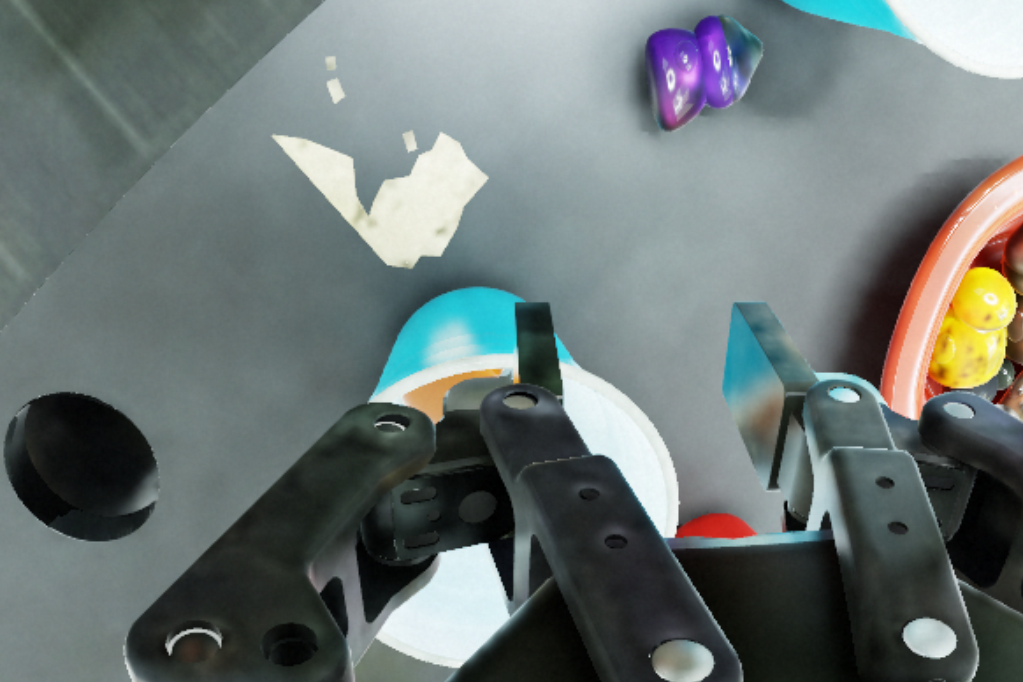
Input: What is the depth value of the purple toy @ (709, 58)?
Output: 282 mm.
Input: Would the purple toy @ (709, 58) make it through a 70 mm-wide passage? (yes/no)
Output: Yes.
